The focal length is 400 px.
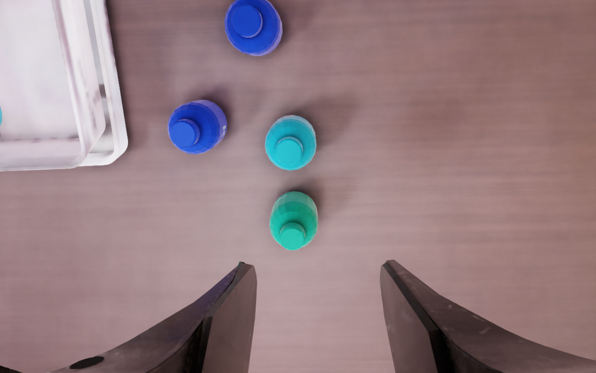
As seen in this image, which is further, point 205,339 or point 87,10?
point 87,10

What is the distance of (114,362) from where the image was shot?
6.9cm

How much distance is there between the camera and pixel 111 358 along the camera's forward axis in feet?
0.236

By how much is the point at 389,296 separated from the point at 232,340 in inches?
1.99

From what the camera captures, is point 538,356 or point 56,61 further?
point 56,61

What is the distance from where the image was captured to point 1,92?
217 millimetres

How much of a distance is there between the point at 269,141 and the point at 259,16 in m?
0.057

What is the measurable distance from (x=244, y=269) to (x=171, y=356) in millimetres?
60

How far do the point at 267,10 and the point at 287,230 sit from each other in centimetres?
10.3

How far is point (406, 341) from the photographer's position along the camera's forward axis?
0.104m

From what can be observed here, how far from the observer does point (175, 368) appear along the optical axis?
74mm

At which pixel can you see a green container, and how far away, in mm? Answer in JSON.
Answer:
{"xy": [296, 203], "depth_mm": 211}

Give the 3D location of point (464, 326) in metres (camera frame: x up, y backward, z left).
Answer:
(-0.028, -0.081, -0.034)

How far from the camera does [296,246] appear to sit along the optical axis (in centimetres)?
19.8

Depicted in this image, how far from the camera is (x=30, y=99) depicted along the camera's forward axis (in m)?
0.217

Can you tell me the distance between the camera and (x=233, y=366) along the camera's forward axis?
4.28 inches

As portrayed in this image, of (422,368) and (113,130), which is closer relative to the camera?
(422,368)

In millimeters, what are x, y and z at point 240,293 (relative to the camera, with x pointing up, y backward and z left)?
(-32, -118, 17)
